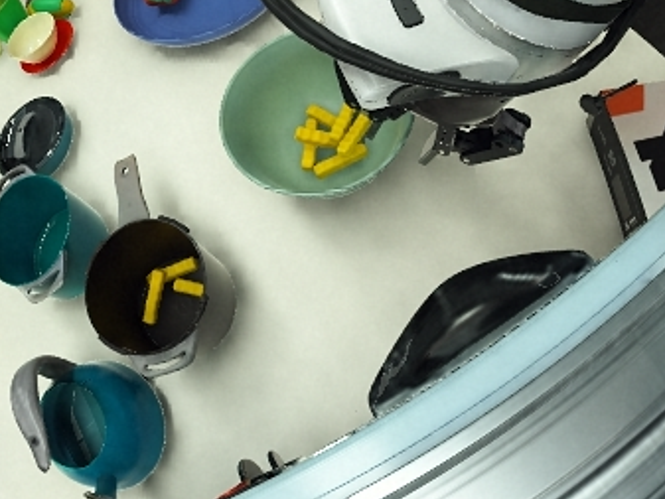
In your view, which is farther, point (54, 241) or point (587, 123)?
point (54, 241)

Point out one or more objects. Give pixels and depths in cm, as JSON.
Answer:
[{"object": "small black pot", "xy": [147, 235], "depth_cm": 42.7}, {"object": "teal pot", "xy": [38, 235], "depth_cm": 50.8}, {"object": "teal kettle", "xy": [85, 423], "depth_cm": 44.6}]

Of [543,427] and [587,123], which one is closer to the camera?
[543,427]

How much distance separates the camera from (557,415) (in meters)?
0.215

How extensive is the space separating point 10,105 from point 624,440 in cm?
75.2

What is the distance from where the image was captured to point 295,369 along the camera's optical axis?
43.6 centimetres

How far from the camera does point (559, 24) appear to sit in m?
0.165

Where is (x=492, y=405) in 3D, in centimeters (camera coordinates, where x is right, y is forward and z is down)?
(7.1, 21.5, 7.1)

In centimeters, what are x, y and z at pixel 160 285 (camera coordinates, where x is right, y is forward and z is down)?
(-15.8, 45.4, 3.5)

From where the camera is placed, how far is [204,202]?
1.624 ft

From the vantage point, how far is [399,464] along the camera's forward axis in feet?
0.701

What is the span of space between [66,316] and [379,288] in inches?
12.74

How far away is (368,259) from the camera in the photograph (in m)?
0.453

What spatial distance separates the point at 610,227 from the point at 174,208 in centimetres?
42.4

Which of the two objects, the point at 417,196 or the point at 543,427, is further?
the point at 417,196

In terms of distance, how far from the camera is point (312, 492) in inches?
8.48

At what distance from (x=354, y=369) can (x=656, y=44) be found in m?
1.501

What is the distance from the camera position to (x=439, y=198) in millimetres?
459
